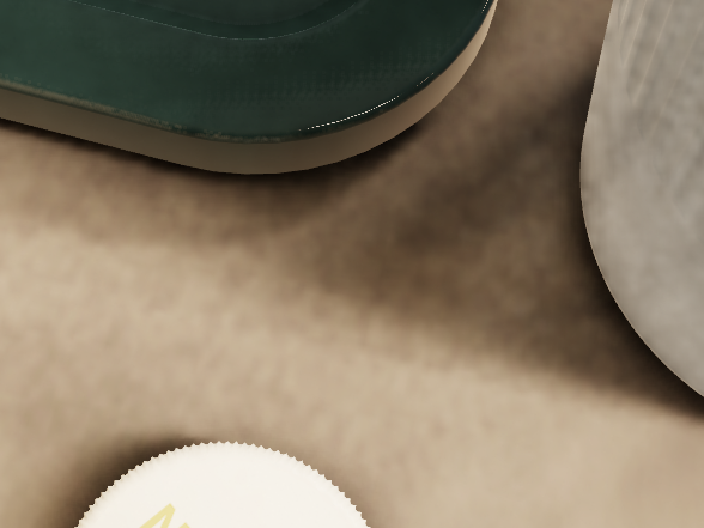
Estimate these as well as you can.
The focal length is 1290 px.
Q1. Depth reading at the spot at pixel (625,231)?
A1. 11.9 centimeters.

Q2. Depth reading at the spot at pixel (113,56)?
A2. 12.9 centimeters.

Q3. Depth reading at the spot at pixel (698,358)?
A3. 12.2 centimeters.

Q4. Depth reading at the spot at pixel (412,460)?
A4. 13.0 centimeters.

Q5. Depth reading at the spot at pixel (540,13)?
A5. 14.7 centimeters.

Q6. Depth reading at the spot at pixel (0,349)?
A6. 13.0 centimeters.

